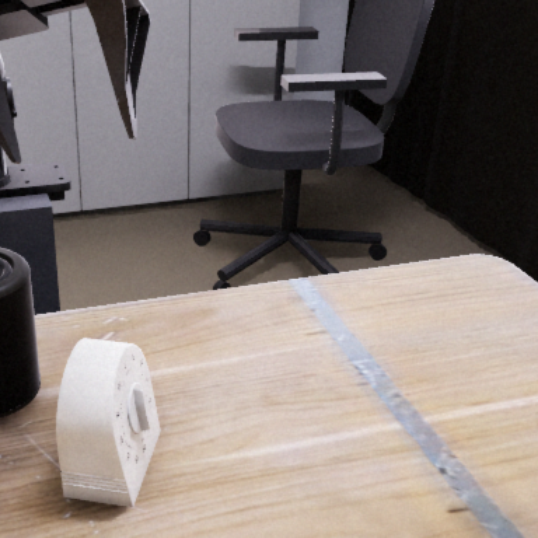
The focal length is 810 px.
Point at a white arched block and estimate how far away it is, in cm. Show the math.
Location: (101, 471)
Opposite edges: (98, 502), (118, 342)
Size in pixels = √((118 - 98)² + (502 - 342)²) = 161 px
Actual size ≈ 10.0 cm
Depth = focal length × actual size / size in pixels = 810 × 10.0 / 161 = 50.3 cm
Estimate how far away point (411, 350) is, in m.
0.655
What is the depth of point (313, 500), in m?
0.505
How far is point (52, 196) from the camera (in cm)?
94.2
